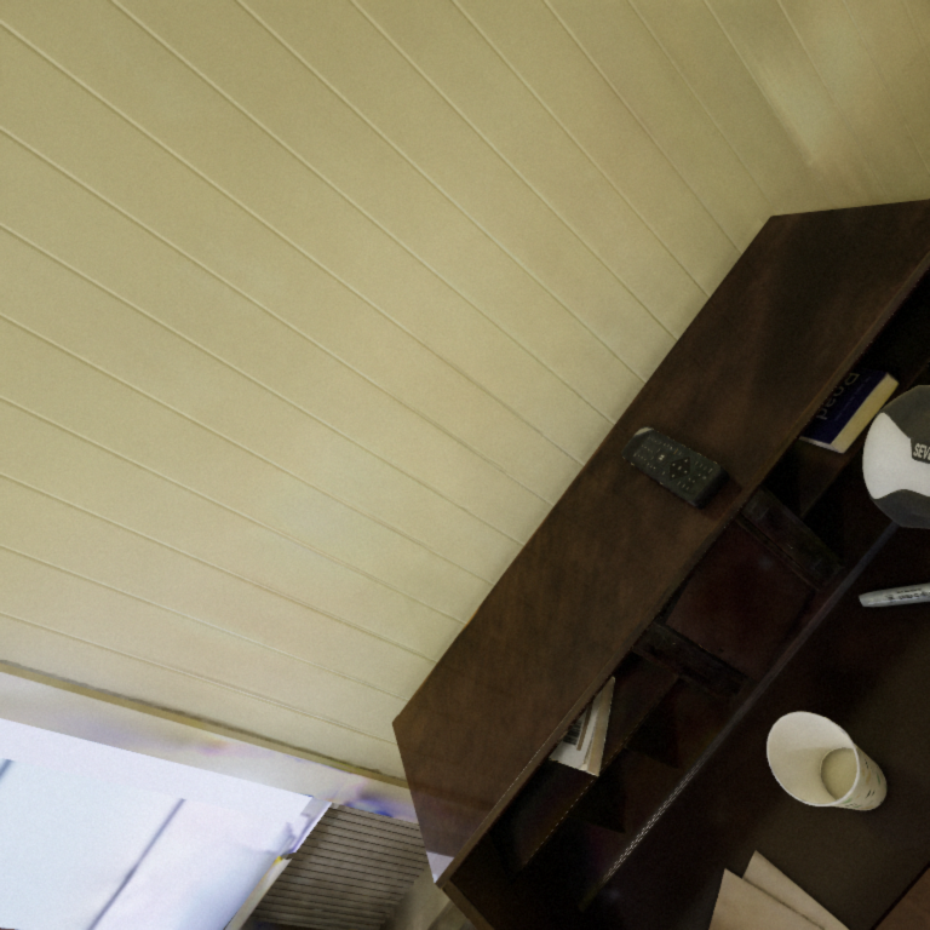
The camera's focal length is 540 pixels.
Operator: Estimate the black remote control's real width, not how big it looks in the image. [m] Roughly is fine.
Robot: 0.06
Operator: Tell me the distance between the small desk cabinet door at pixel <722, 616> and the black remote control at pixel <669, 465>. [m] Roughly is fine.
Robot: 0.20
